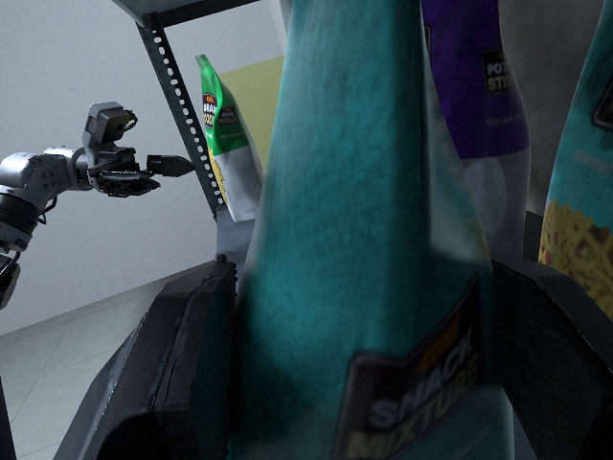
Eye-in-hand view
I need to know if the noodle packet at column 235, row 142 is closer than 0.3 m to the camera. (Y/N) N
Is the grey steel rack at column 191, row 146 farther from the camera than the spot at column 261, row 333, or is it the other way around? grey steel rack at column 191, row 146
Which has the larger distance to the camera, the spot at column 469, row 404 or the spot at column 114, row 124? spot at column 114, row 124
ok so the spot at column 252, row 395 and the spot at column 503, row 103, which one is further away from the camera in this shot spot at column 503, row 103
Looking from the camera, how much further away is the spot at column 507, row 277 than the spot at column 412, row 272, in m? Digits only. 0.037
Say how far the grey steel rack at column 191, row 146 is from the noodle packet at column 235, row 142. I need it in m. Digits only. 0.187
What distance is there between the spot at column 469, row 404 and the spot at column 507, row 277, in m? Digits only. 0.026
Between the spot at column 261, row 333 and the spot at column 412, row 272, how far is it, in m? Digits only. 0.036
